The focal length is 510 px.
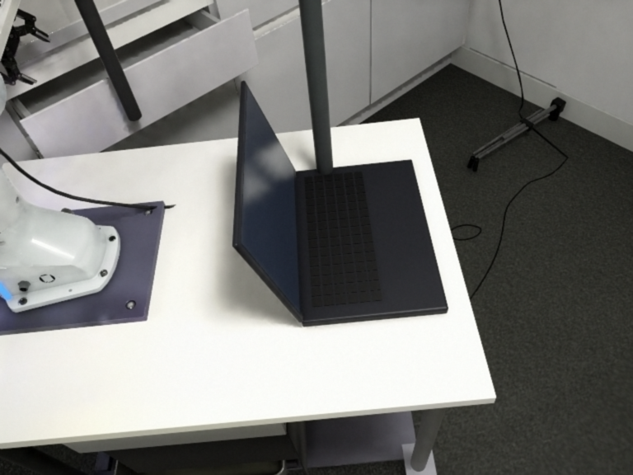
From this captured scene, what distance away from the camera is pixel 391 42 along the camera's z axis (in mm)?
1982

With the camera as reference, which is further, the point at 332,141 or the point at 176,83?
the point at 176,83

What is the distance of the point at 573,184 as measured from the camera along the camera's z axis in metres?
1.927

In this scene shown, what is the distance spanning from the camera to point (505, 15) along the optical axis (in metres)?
2.109

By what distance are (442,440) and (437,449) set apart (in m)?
0.027

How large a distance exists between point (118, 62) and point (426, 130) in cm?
142.6

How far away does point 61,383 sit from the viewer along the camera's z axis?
777mm

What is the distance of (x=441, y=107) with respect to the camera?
2.265m

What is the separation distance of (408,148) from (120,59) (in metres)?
0.880

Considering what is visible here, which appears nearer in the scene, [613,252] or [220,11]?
[220,11]

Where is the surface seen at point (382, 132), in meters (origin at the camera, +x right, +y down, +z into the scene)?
(0.139, -0.220, 1.059)

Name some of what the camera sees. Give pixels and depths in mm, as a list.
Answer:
- laptop (361, 259): 847 mm
- stand (558, 104): 2078 mm

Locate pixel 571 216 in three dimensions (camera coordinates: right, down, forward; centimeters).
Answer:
(92.5, -7.6, 183.3)

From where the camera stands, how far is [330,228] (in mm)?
892

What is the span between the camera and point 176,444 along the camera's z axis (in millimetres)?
985

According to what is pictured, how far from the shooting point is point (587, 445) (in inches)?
53.37

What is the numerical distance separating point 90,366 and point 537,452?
1.165m

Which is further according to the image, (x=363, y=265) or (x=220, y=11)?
(x=220, y=11)
